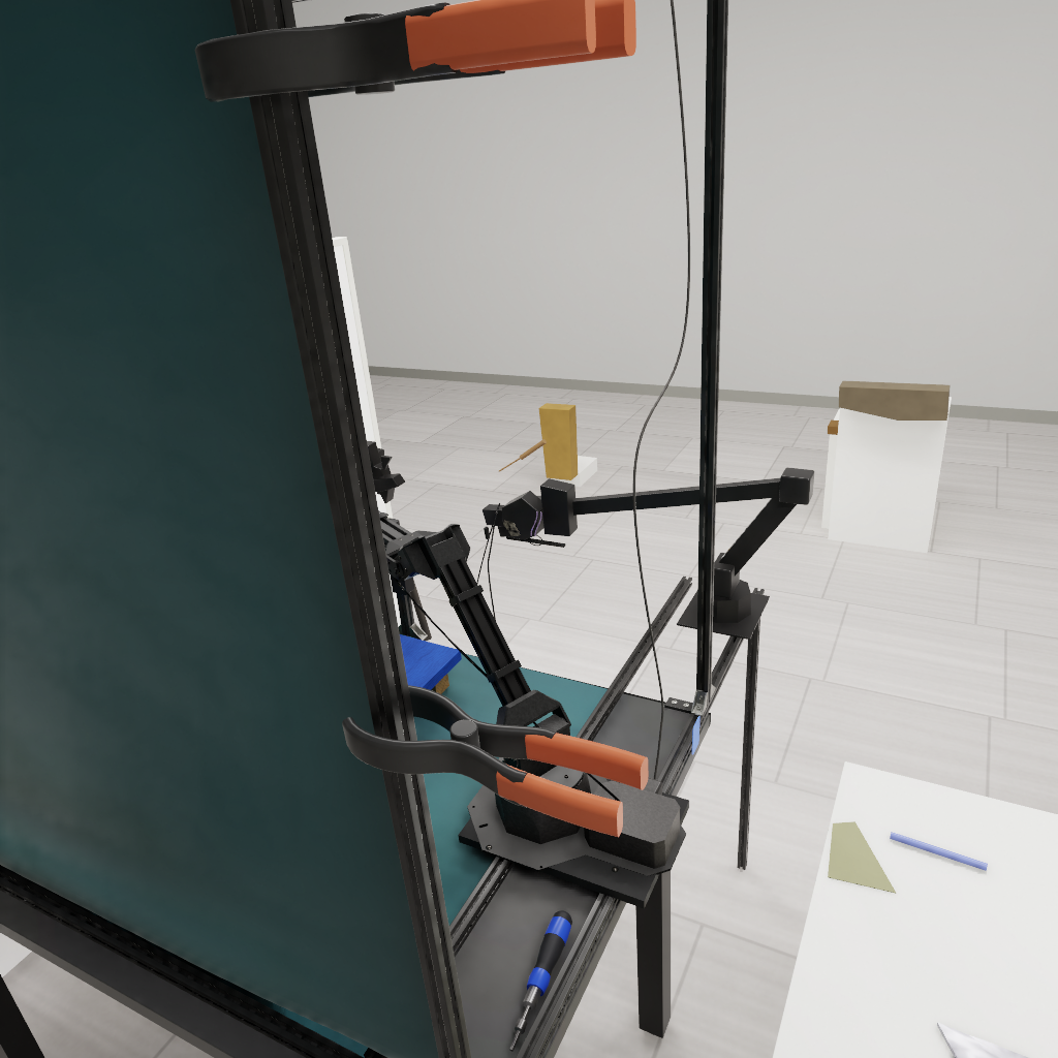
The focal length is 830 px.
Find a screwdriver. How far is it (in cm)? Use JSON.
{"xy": [556, 943], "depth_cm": 98.4}
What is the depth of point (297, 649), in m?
0.595
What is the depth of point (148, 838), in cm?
84.8
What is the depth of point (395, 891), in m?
0.672
